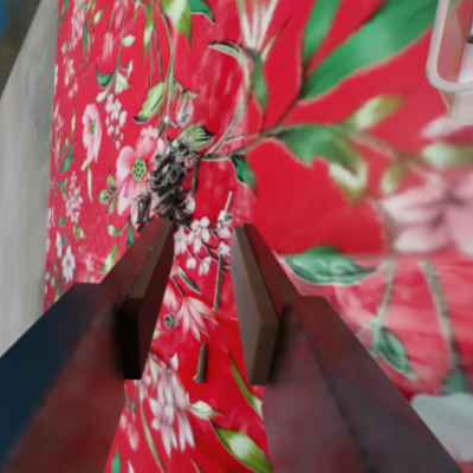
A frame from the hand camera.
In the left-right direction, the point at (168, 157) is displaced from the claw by 3 centimeters to the left.
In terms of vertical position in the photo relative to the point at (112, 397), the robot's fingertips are further up.
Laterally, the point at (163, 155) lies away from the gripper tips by 3 centimeters to the left.
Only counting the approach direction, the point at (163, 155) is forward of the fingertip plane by 12 centimeters.
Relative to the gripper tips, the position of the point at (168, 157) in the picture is higher.
